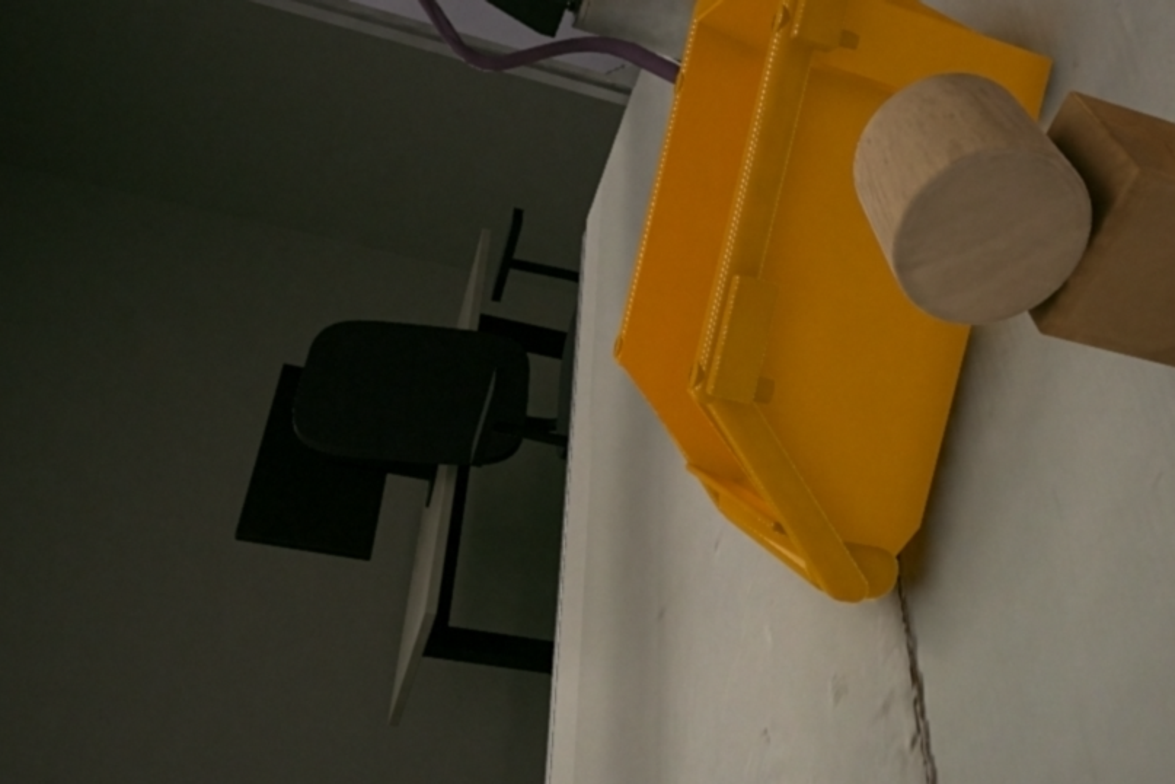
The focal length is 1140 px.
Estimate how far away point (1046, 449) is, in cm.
28.2
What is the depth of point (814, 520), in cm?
31.1
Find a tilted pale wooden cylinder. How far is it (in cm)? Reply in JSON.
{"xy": [987, 178], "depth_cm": 16.3}
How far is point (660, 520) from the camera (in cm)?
62.0
